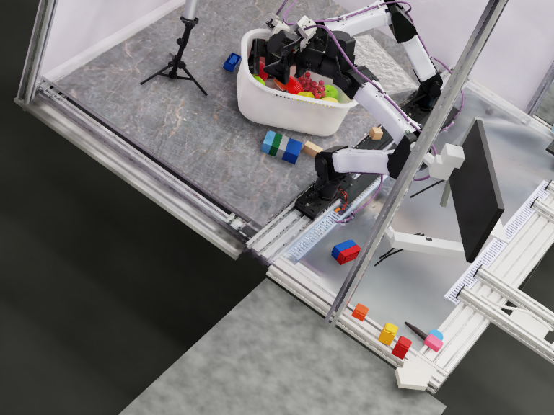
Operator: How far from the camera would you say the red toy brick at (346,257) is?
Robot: About 3.39 m
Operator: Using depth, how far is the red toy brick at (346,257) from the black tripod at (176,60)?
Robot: About 0.77 m
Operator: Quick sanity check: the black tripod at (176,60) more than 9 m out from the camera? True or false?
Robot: False
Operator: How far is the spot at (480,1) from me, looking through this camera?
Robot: About 4.09 m
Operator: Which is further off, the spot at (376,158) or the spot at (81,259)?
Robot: The spot at (81,259)
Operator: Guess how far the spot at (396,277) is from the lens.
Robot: About 3.43 m
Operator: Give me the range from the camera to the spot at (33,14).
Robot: About 5.02 m
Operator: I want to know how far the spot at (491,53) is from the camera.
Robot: About 4.16 m
